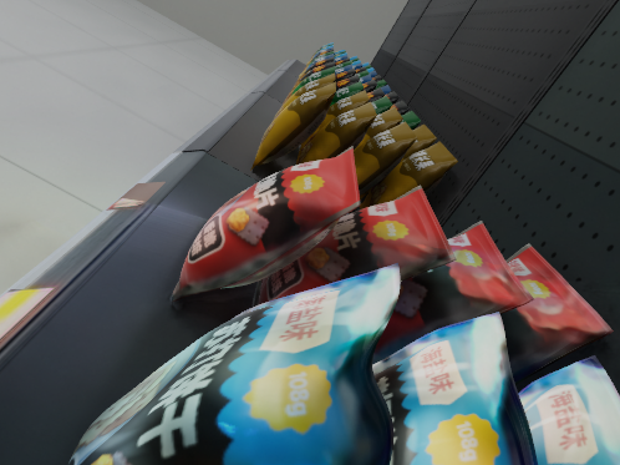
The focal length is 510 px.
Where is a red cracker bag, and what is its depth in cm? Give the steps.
Pixel: (232, 244)
Opposite edges: (179, 279), (356, 173)
Size in the image = sqrt((356 - 179)**2 + (279 - 173)**2) = 206 px
Actual size ~ 16.0 cm
Distance = focal length * actual size / size in the image = 510 * 16.0 / 206 = 39.6 cm
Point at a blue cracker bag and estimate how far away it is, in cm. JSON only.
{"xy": [303, 440], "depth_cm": 13.9}
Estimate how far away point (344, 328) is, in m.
0.182
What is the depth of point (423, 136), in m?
0.892
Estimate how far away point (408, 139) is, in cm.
72.7
